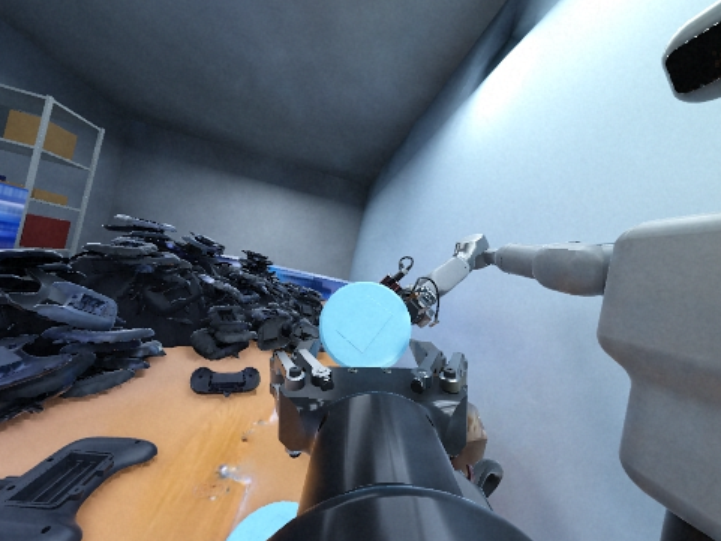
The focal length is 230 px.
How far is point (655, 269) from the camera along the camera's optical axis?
326mm

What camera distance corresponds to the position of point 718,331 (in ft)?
0.88

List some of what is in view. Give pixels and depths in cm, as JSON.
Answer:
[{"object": "black controller back shell", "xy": [2, 531], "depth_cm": 16.8}, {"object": "dark casing", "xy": [122, 336], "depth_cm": 36.2}]

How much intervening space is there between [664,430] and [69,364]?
0.81 metres

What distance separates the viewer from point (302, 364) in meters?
0.14

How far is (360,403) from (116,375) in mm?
522

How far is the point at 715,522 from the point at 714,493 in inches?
1.07

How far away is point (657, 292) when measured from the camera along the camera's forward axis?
320 mm

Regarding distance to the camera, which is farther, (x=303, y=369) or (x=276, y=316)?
(x=276, y=316)

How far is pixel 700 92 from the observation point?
0.34 m

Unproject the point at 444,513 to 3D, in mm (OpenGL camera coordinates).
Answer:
(13, -38, -36)

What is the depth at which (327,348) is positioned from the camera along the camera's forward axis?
0.688 feet

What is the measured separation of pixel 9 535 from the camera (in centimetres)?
16.7

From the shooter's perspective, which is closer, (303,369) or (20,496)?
(303,369)

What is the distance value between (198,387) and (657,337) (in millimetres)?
711

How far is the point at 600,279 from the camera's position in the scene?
42.4 cm

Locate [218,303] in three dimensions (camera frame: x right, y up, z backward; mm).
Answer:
(-421, -98, -654)

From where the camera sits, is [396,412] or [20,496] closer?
[396,412]
